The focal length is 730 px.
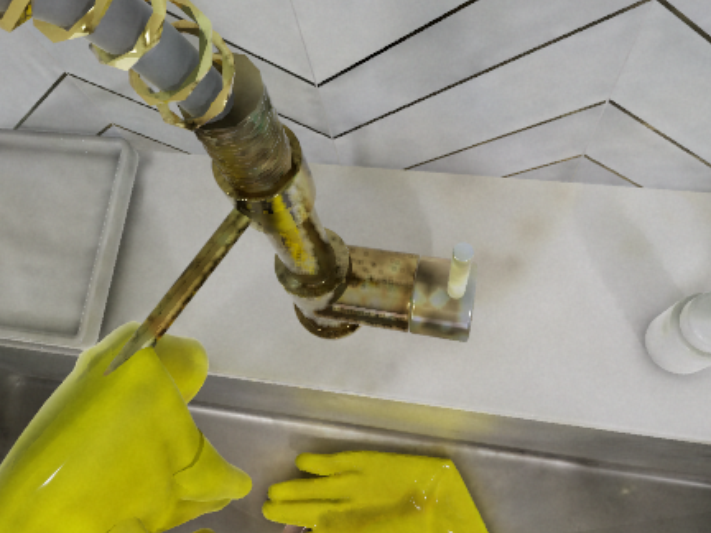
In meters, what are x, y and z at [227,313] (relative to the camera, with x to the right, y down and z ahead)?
(-0.083, 0.030, 0.471)

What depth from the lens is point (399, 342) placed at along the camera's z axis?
45.5 cm

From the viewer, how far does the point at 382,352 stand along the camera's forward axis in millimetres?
454

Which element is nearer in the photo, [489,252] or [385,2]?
[385,2]

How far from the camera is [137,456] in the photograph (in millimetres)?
262

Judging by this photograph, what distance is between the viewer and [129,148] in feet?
1.604

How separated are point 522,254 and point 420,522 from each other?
29.3cm

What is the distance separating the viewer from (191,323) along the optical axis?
1.547ft

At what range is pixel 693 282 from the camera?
17.62 inches

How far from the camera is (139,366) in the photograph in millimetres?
255

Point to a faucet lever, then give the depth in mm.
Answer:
(438, 275), 386 mm

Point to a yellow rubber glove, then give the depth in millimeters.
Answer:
(415, 519), 644 millimeters

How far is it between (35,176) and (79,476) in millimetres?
320

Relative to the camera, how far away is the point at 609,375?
43.8 centimetres

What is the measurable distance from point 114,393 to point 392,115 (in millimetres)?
232

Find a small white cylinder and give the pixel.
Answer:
(688, 339)

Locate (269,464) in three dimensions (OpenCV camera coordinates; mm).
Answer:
(-80, 181, 674)

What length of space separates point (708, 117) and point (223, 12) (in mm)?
246

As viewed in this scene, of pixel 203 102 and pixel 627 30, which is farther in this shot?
pixel 627 30

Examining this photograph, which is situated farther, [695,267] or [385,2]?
[695,267]
